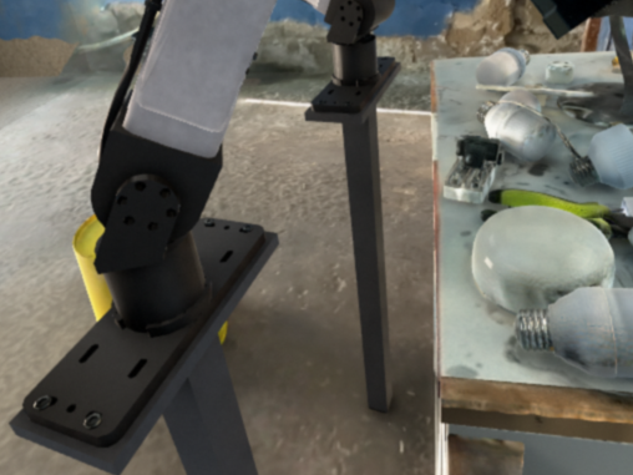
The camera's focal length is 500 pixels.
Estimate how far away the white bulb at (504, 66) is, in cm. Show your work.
Physical size ≈ 6.3 cm
Edge pixels: (477, 65), (525, 67)
Size in the image = √((525 − 477)² + (67 − 65)²) = 48 px
Depth = focal length × physical size / size in the image = 500 × 6.3 / 48 = 65.6 cm
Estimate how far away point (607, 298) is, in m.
0.28
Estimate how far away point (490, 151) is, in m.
0.47
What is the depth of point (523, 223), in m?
0.35
